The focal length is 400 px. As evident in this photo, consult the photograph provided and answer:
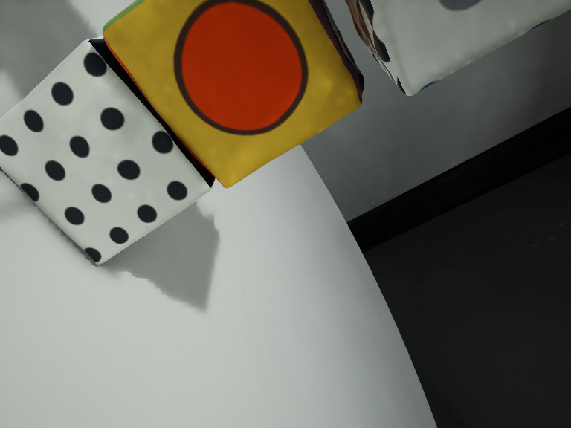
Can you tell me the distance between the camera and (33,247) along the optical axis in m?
0.177

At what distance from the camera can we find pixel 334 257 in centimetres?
64.7

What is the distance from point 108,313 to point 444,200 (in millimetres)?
1264

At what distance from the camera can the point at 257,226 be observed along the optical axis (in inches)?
16.54

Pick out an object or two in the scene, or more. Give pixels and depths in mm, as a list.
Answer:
- multicoloured toy cube (247, 79): 156 mm

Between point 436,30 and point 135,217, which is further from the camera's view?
point 135,217

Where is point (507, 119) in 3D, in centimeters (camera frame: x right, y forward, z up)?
(64.4, 115.2, 27.5)

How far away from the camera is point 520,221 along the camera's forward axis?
42.97 inches

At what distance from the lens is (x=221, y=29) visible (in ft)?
0.478

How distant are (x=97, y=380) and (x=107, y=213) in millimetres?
74

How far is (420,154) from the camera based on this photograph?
3.972ft

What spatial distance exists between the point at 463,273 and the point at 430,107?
473 mm

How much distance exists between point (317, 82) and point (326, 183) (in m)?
1.115

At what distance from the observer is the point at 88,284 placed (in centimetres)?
19.4

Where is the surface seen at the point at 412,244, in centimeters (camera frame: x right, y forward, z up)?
(40.6, 127.0, -9.9)

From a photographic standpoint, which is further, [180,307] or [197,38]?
[180,307]

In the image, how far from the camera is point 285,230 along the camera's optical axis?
0.492 metres

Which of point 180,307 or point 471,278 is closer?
point 180,307
